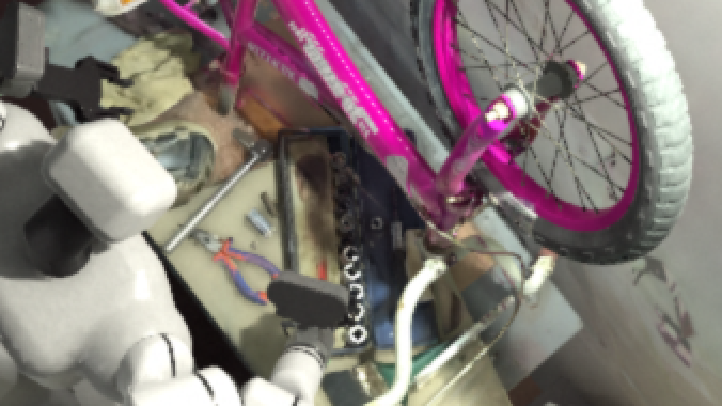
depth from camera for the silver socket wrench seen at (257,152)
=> About 1.93 m.
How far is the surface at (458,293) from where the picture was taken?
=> About 1.95 m.
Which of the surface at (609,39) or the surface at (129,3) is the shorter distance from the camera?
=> The surface at (609,39).
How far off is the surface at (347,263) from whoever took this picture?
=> About 1.92 m.
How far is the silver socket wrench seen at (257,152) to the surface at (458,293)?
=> About 0.36 m.
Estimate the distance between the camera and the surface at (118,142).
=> About 1.30 m.
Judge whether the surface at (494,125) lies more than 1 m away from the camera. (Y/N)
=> Y.
